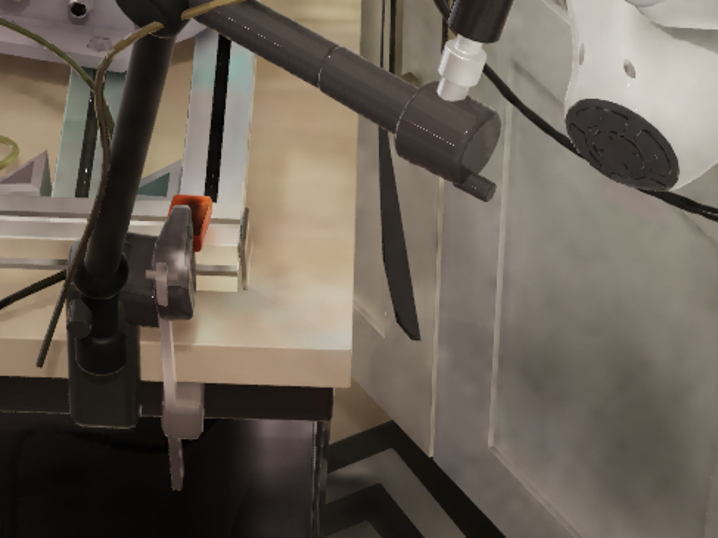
Q: Estimate the camera's range to the spot at pixel (426, 493). Roughly is fine.
A: Around 2.9 m.
Q: Can you tell how far the spot at pixel (359, 401) is from the camera? Roughly is fine.
A: Around 3.0 m.
Q: What's the z-distance of the spot at pixel (3, 257) from the camera? Roughly is fine.
A: Around 2.0 m.
Q: What's farther from the viewpoint: the spot at pixel (702, 61) or the spot at pixel (471, 49)?
A: The spot at pixel (702, 61).
Q: Compared to the spot at pixel (276, 24), how much farther from the lens is the spot at pixel (92, 297)? Roughly is fine.
A: Around 0.4 m.
Q: What's the length of the vector from the spot at pixel (359, 401) to the spot at pixel (276, 24)? Roughly is fine.
A: Around 1.5 m.
